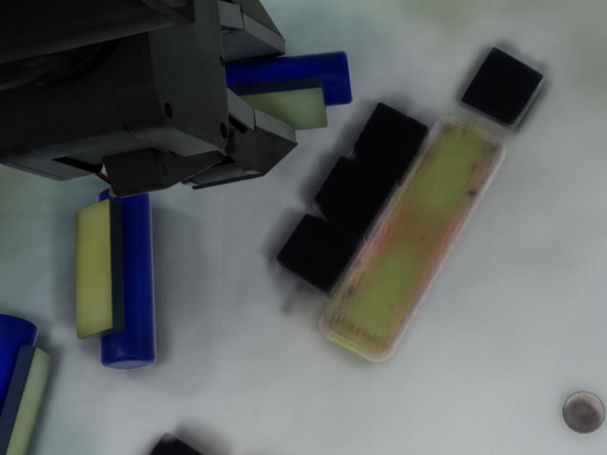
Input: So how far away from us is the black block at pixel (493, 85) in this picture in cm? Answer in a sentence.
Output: The black block at pixel (493, 85) sits 51.6 cm from the camera.
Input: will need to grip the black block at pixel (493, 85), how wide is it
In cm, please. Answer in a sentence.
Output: A grasp on the black block at pixel (493, 85) requires a jaw opening of about 2.5 cm.
